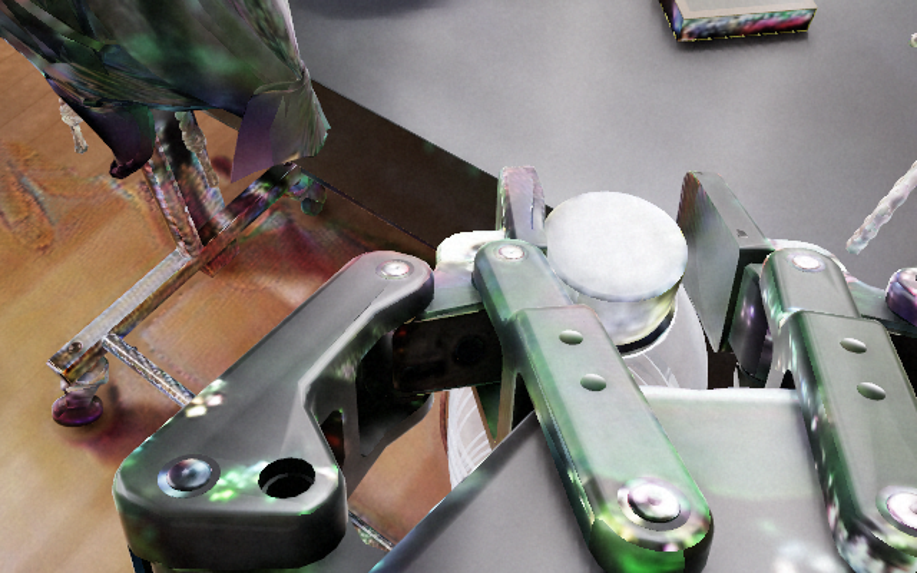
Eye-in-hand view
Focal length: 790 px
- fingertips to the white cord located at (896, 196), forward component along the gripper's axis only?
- 4.6 cm.
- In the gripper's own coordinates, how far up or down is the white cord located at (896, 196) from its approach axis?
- Down by 1.8 cm.
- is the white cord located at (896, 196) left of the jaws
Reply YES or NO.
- NO.
